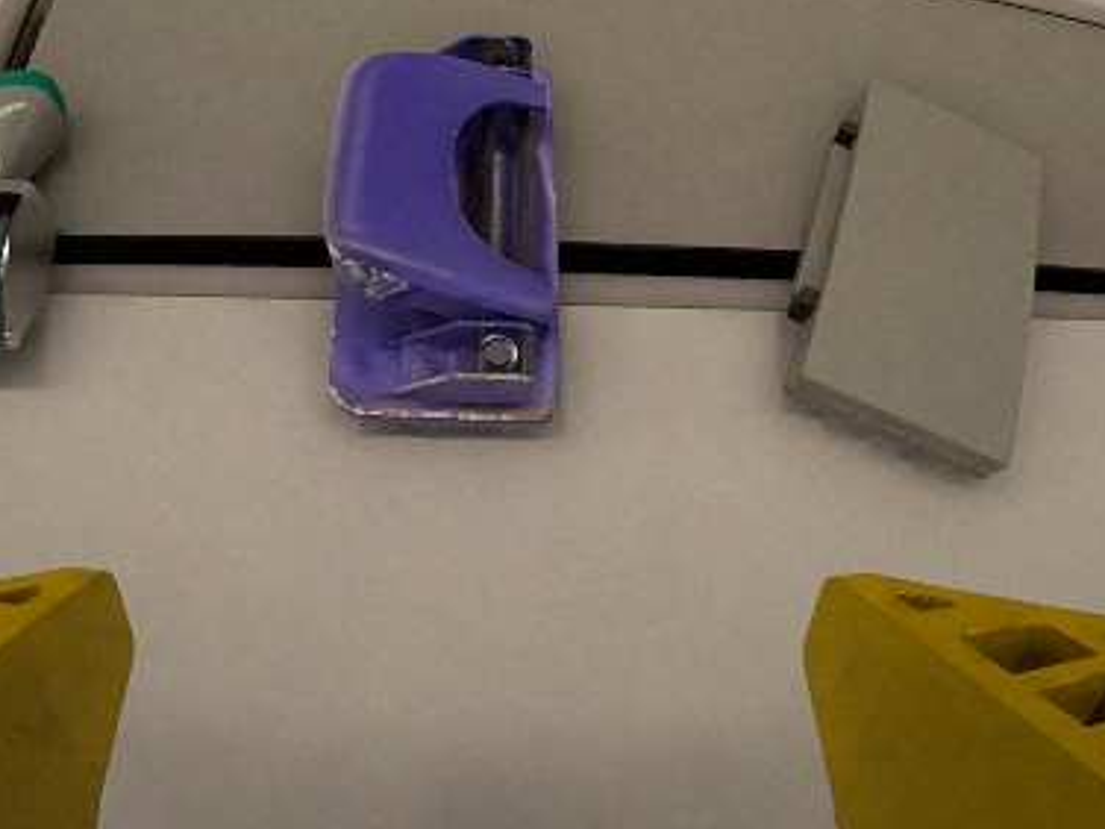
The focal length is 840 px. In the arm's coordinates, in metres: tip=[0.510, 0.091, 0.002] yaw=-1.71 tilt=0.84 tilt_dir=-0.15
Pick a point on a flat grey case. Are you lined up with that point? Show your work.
Flat grey case: pixel (944, 339)
Spot straight below the gripper: (463, 644)
Offset right in the picture ≈ 0.114 m
Offset up in the picture ≈ 0.061 m
Picture right, in the arm's axes = (cos(yaw), sin(yaw)) = (cos(-1.71), sin(-1.71)) = (-0.139, -0.990)
Picture up, in the arm's axes = (-sin(yaw), cos(yaw)) = (0.990, -0.139)
Move = offset right × picture right + offset up × picture up = 0.114 × (-0.139, -0.990) + 0.061 × (0.990, -0.139) = (0.045, -0.121) m
Target = tip + move = (0.510, 0.091) + (0.045, -0.121) = (0.555, -0.030) m
Distance to move = √(0.045² + (-0.121)²) = 0.129 m
Lined up (within 0.02 m)? 0.129 ≥ 0.02, so no
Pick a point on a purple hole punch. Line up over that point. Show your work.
Purple hole punch: pixel (462, 304)
Spot straight below the gripper: (463, 644)
Offset right in the picture ≈ 0.000 m
Offset up in the picture ≈ 0.065 m
Picture right, in the arm's axes = (cos(yaw), sin(yaw)) = (cos(-1.71), sin(-1.71)) = (-0.139, -0.990)
Picture up, in the arm's axes = (-sin(yaw), cos(yaw)) = (0.990, -0.139)
Move = offset right × picture right + offset up × picture up = 0.000 × (-0.139, -0.990) + 0.065 × (0.990, -0.139) = (0.064, -0.009) m
Target = tip + move = (0.510, 0.091) + (0.064, -0.009) = (0.574, 0.082) m
Distance to move = √(0.064² + (-0.009)²) = 0.065 m
Lined up before the move (within 0.02 m)? 0.065 ≥ 0.02, so no
